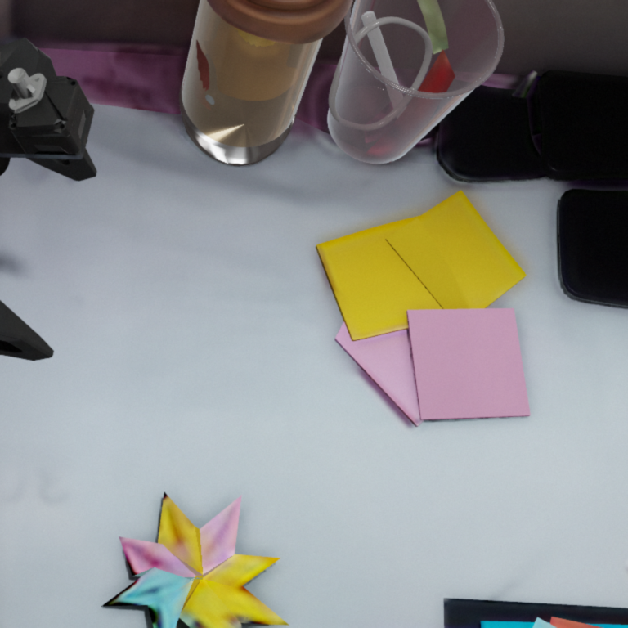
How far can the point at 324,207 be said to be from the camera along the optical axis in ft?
2.95

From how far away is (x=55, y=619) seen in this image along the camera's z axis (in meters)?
0.76

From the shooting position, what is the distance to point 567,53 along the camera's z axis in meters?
0.95

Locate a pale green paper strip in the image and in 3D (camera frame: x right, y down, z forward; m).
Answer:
(431, 6), at (0.073, -0.192, 0.857)

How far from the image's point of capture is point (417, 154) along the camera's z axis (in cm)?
92.8

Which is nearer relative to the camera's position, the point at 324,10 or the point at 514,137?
the point at 324,10

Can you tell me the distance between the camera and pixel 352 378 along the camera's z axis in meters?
0.85

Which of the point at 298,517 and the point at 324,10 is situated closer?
the point at 324,10

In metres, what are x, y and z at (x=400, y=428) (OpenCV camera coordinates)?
(0.053, 0.070, 0.846)

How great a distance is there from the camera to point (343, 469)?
82.8cm

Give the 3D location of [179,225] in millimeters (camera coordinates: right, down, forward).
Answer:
(-86, -57, 874)

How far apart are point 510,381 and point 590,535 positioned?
10.7 centimetres

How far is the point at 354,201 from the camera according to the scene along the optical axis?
90.4 centimetres

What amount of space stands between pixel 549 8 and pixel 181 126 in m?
0.25

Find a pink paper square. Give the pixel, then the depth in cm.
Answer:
(460, 367), 86.2 cm

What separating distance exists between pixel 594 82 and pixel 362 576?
1.294ft

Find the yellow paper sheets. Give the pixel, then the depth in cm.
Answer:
[461, 219], 90.8 cm

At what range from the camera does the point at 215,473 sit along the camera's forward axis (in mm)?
813

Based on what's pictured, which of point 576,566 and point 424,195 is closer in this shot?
point 576,566

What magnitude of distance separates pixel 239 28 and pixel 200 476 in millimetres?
261
